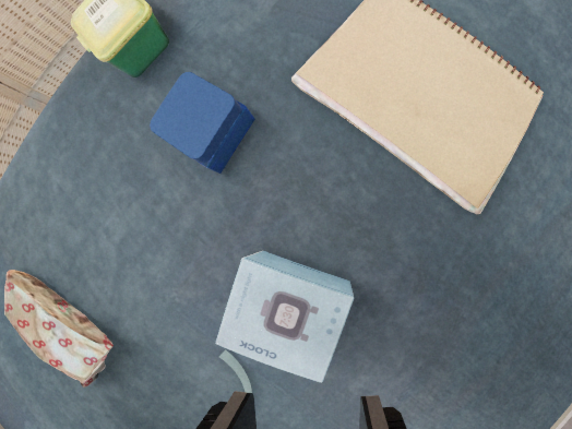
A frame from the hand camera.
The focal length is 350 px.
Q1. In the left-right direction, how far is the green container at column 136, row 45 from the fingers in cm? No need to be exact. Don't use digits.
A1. Left eighteen centimetres.

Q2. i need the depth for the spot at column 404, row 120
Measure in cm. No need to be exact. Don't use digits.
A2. Thirty-one centimetres.

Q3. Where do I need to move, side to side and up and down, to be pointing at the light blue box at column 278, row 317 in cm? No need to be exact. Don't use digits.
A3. Left three centimetres, up one centimetre.

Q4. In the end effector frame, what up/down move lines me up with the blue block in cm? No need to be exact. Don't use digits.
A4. Up sixteen centimetres.

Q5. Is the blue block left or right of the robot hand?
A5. Left.

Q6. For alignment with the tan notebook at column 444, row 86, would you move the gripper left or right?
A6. Right.

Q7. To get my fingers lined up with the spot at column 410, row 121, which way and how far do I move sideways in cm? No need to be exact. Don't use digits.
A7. Right eight centimetres.

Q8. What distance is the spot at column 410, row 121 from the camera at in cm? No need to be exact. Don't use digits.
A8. Thirty-one centimetres.

